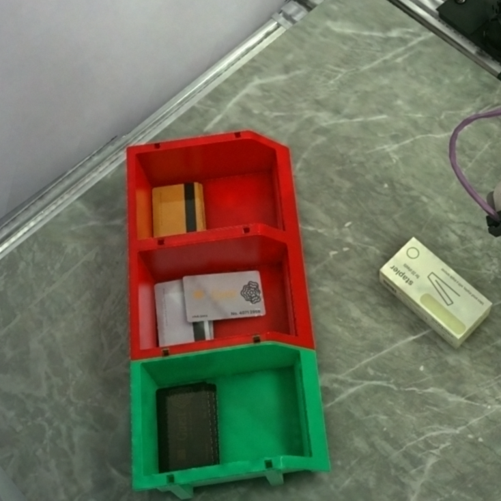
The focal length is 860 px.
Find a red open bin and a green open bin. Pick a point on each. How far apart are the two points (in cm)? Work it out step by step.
Red open bin: at (158, 263), depth ~ 94.0 cm
Green open bin: at (254, 399), depth ~ 90.7 cm
Difference across the image ~ 17.7 cm
Depth difference = 94.0 - 90.7 = 3.3 cm
Straight-line distance = sqrt(difference across the image**2 + depth difference**2) = sqrt(17.7**2 + 3.3**2) = 18.0 cm
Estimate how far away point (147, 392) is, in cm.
86.6
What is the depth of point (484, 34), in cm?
111.3
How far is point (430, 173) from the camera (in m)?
1.037
